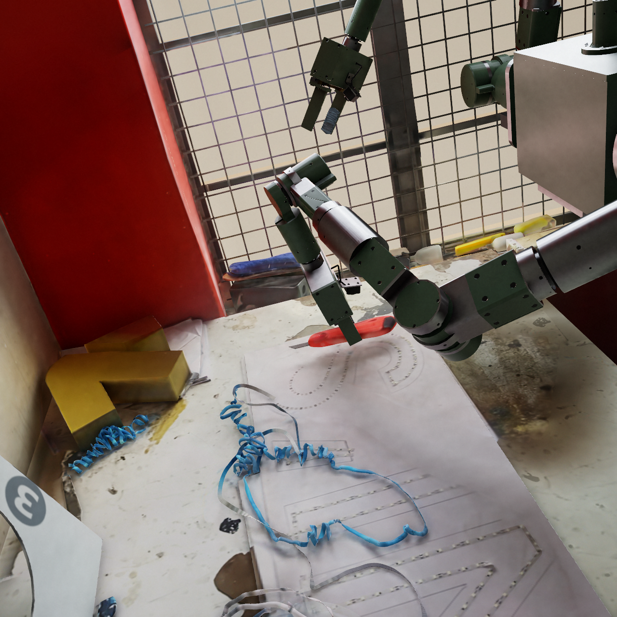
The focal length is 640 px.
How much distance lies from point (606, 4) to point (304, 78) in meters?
0.614

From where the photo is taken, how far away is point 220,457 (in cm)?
97.4

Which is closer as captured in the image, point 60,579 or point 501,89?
point 60,579

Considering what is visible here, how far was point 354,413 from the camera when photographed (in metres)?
0.992

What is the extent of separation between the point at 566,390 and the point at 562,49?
0.513 metres

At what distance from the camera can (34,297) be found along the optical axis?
1.265 m

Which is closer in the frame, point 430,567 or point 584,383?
point 430,567

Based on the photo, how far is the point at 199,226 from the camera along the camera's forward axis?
54.76 inches

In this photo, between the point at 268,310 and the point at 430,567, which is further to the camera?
the point at 268,310

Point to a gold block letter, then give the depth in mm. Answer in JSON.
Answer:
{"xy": [90, 403], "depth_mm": 1082}

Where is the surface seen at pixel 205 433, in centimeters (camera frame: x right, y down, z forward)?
(-16.7, 20.1, 103.4)

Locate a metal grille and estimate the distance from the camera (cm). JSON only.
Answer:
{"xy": [225, 259], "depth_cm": 147.2}

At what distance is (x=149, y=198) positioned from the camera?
121.9 centimetres

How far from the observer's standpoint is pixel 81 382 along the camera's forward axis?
1136mm

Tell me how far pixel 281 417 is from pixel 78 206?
0.568 metres

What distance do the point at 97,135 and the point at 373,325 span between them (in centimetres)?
60.2

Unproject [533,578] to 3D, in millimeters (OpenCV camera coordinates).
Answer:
(244, 292, 692)

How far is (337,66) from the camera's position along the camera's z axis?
1156 mm

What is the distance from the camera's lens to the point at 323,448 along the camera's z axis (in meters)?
0.917

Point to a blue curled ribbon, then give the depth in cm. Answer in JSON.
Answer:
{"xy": [322, 451], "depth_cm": 92.1}
